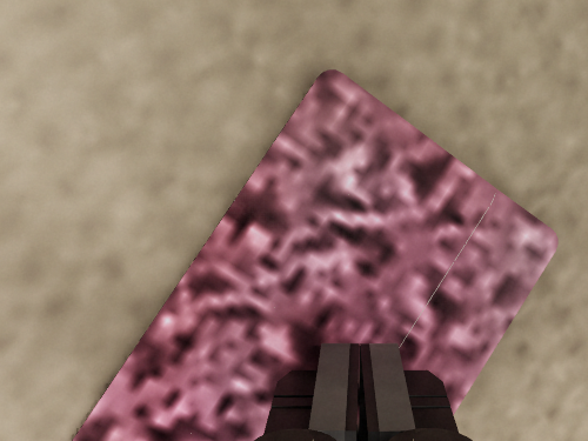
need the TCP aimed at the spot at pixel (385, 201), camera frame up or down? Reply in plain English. Move up in the image.
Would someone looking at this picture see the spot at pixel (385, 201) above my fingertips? Yes.
